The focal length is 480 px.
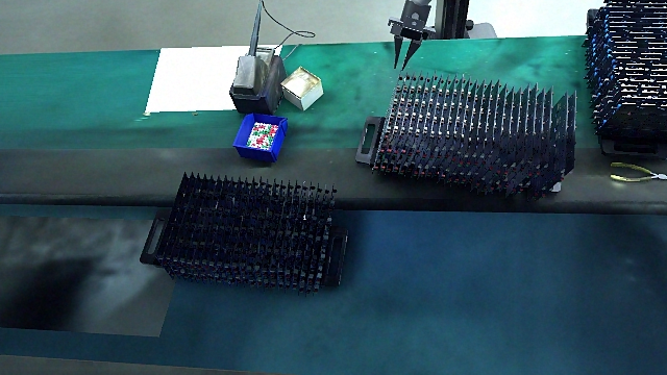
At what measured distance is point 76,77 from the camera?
4.966ft

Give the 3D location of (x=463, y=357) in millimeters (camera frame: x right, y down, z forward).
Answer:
(266, 349, 984)

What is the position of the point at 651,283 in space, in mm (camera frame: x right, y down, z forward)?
(668, 202, 1009)

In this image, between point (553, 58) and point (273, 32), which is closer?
point (553, 58)

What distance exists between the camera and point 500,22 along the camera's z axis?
93.62 inches

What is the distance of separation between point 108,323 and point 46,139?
63.0 centimetres

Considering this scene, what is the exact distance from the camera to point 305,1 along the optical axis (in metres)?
2.620

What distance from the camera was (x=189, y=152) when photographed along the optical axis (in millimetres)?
1319

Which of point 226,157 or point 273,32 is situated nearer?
point 226,157

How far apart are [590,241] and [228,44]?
2.041m

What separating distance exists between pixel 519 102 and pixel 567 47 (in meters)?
0.428

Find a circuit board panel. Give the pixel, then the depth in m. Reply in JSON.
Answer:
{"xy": [397, 90], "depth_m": 1.118}

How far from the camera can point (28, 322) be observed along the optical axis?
1135 millimetres

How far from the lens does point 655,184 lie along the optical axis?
3.654ft

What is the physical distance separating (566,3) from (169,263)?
2.297m

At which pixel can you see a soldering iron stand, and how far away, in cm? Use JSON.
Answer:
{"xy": [254, 68], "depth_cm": 123.2}

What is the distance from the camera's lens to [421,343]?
1.007 metres

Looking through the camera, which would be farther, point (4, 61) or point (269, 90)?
point (4, 61)

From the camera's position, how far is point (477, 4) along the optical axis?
2.455 meters
